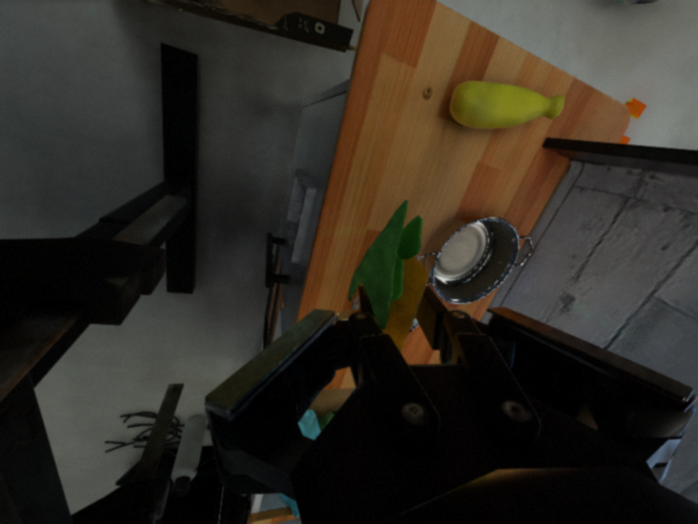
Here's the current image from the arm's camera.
So how far away from us is the yellow carrot toy located at column 393, row 307 in this picture?
a. 3.1 inches
b. 5.5 inches
c. 1.7 inches
Answer: b
So how far away from us is the silver pot located at column 491, row 251 in this picture?
a. 6.8 inches
b. 21.0 inches
c. 12.0 inches
d. 36.8 inches
Answer: c
So how far away from us is the yellow banana located at column 512, row 112 in this picture?
a. 8.3 inches
b. 14.6 inches
Answer: a
So how far away from us is the surface at column 267, row 498 in this picture?
a. 44.4 inches
b. 19.4 inches
c. 29.3 inches
Answer: b
So how far away from us is the surface at column 590, row 454 in this picture?
a. 2.5 inches
b. 1.6 inches
c. 0.7 inches
d. 1.0 inches
Answer: a
